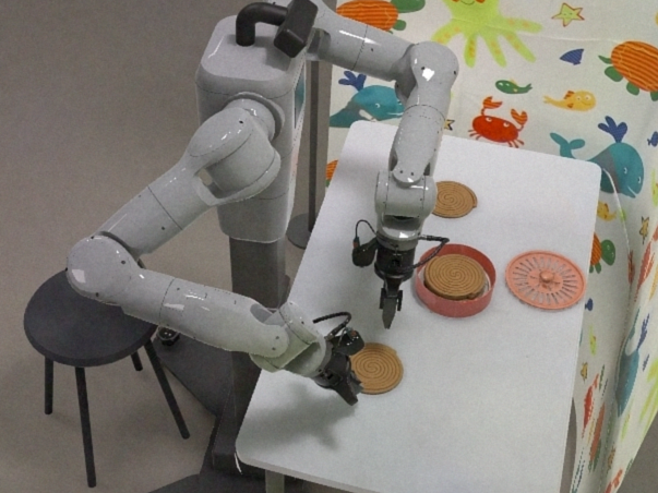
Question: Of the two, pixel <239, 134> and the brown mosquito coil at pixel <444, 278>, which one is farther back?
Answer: brown mosquito coil at pixel <444, 278>

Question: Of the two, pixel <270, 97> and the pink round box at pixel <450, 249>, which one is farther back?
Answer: pink round box at pixel <450, 249>

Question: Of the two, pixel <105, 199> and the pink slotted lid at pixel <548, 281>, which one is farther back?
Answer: pixel <105, 199>

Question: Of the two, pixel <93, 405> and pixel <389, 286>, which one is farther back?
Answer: pixel <93, 405>

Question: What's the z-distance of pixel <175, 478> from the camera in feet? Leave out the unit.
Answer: 8.5

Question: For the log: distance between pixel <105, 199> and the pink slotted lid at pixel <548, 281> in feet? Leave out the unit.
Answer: 5.6

